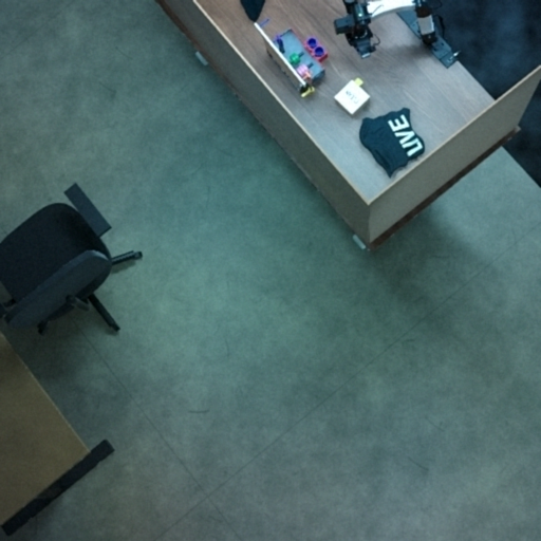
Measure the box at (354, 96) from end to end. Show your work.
Actual span ≈ 11.8 cm
Edge pixels: (342, 109), (362, 89)
Span in the image = √((362 − 342)² + (109 − 89)²) = 28 px
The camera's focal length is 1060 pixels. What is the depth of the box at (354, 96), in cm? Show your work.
Depth = focal length × actual span / span in the image = 1060 × 11.8 / 28 = 446.7 cm
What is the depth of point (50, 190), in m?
5.390
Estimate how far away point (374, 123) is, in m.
4.463
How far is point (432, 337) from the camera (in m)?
5.038
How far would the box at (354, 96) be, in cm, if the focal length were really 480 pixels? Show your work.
Depth = focal length × actual span / span in the image = 480 × 11.8 / 28 = 202.3 cm
